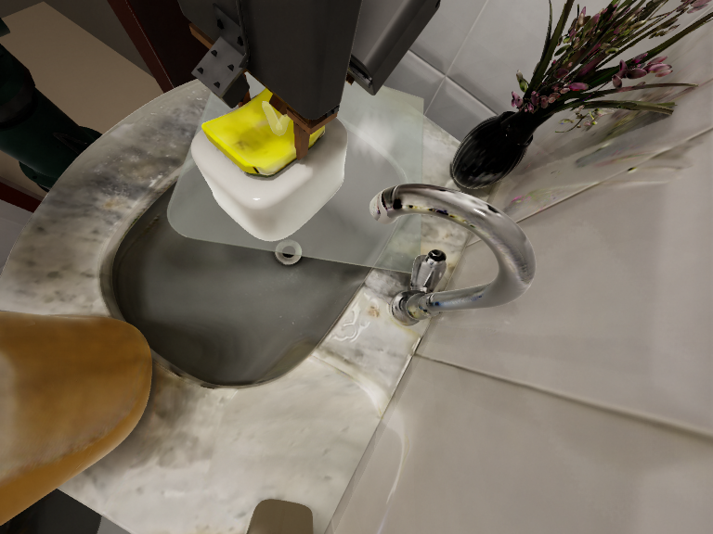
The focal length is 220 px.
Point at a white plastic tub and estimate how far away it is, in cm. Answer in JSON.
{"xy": [282, 205], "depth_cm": 25.6}
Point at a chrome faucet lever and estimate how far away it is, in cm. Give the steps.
Pixel: (423, 268)
Opposite edges: (412, 269), (443, 274)
Size in pixels = sqrt((443 - 412)^2 + (274 - 269)^2) = 31 px
Physical size ≈ 4.1 cm
Distance from the camera = focal length * physical size / size in pixels = 220 * 4.1 / 31 = 29.1 cm
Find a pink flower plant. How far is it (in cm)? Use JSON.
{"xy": [509, 145], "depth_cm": 31.5}
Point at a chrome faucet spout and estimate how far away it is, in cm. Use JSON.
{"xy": [512, 266], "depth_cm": 13.6}
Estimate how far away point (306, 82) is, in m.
0.15
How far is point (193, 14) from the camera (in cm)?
16.7
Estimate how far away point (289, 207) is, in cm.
26.8
